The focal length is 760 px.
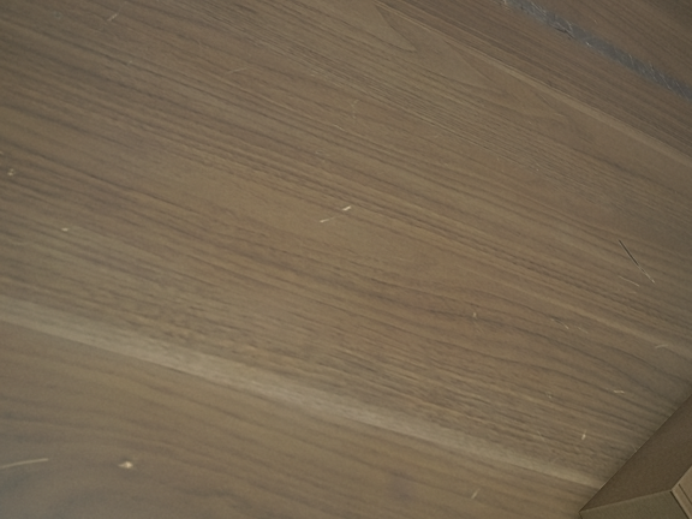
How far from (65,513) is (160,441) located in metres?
0.045

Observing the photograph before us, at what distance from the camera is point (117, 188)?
0.359 metres

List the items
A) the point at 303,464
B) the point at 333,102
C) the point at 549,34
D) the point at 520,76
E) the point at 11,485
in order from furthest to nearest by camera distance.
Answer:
the point at 549,34, the point at 520,76, the point at 333,102, the point at 303,464, the point at 11,485

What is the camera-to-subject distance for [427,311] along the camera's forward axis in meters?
0.415

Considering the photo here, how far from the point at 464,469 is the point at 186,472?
0.142 m

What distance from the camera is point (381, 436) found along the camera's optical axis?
369 mm

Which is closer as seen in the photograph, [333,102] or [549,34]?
[333,102]

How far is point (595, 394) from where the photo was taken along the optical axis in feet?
1.473

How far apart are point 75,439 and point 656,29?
1.971 feet

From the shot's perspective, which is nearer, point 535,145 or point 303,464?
point 303,464

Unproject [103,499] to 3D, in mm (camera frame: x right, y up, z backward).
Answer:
(-94, -93, -300)

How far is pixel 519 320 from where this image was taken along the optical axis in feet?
1.460

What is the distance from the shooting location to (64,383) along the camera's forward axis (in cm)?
31.1

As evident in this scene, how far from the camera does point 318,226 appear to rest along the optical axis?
1.328ft

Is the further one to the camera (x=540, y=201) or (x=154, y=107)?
(x=540, y=201)

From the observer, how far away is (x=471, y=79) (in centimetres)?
51.8

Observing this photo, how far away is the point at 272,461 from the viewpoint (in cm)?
33.8

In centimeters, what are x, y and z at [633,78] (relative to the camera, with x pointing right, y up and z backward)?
(23.6, 14.9, -62.0)

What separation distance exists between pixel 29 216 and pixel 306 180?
0.467ft

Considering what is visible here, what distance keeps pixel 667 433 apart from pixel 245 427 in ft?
0.833

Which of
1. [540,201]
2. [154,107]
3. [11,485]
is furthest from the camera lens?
[540,201]

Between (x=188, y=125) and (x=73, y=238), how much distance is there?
89 millimetres

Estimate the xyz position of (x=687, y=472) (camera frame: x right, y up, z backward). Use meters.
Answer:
(0.163, -0.102, -0.360)
